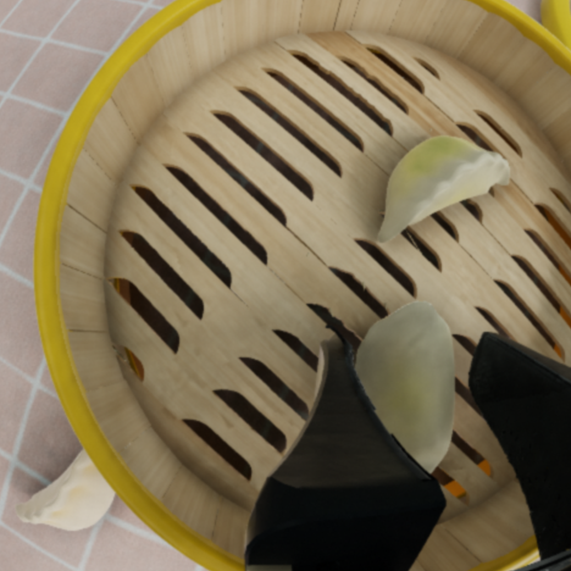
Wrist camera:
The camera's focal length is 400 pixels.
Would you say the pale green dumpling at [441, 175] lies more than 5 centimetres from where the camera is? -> yes
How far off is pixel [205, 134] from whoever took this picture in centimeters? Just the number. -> 13.7
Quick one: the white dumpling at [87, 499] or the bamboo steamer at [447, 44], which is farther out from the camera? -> bamboo steamer
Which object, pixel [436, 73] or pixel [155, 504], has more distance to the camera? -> pixel [436, 73]
